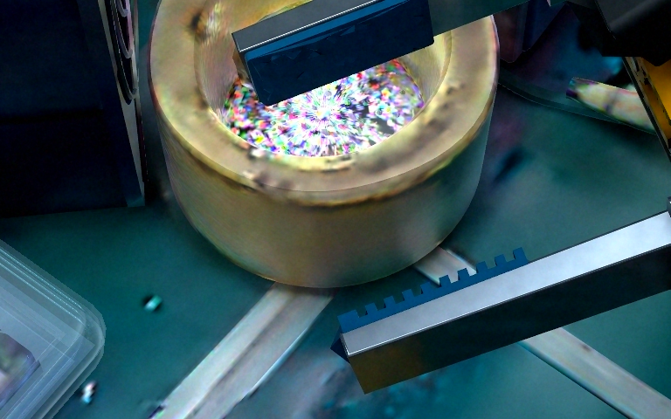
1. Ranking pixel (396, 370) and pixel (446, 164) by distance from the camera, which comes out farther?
pixel (446, 164)
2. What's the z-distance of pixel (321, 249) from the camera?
52.3 centimeters
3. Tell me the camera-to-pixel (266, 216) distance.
51.0 centimeters
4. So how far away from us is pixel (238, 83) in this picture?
55.9 centimeters
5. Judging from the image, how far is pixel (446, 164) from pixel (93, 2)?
10.6 centimeters
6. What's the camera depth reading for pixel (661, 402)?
52.9 centimeters
